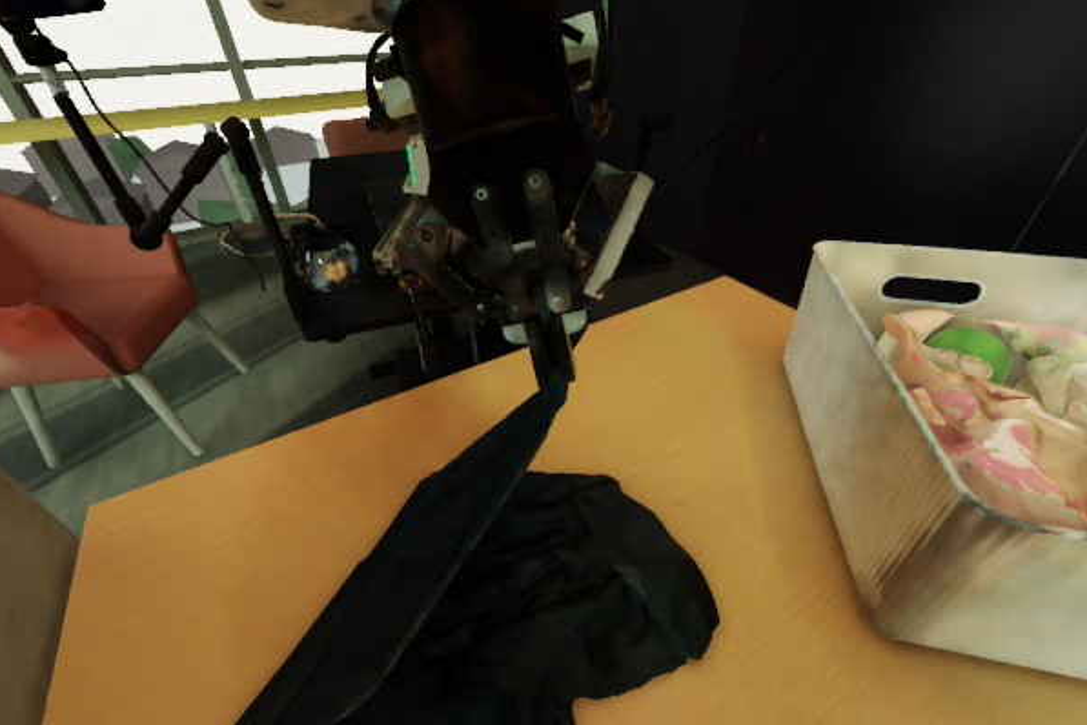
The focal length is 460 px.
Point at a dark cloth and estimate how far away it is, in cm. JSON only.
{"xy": [368, 718], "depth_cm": 30.9}
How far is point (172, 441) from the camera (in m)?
1.525
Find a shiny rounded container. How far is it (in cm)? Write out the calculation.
Position in the image: (325, 274)
Opposite edges: (326, 236), (339, 289)
Apparent size = √((339 - 326)² + (289 - 236)²) = 55 px
True size ≈ 9.2 cm
Distance = focal length · true size / apparent size = 460 · 9.2 / 55 = 76.9 cm
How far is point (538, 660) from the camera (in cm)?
33.4
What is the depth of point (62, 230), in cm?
144.8
